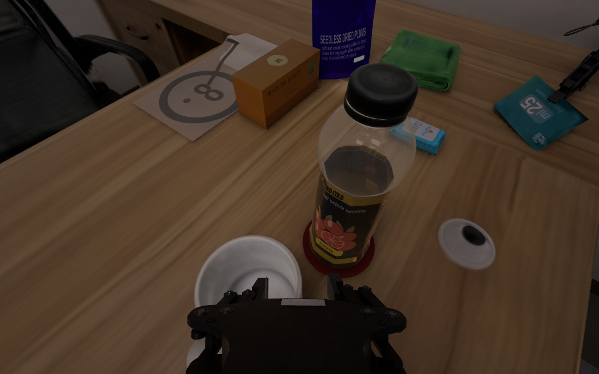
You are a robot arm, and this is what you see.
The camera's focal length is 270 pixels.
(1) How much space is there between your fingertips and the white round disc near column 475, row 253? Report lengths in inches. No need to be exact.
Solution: 11in
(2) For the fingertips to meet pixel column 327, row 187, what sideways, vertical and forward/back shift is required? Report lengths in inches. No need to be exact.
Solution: Right by 1in, then up by 3in, then forward by 1in
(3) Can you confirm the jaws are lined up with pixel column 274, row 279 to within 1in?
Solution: No
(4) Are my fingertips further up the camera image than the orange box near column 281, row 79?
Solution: No
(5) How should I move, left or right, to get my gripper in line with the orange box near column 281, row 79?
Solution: Left
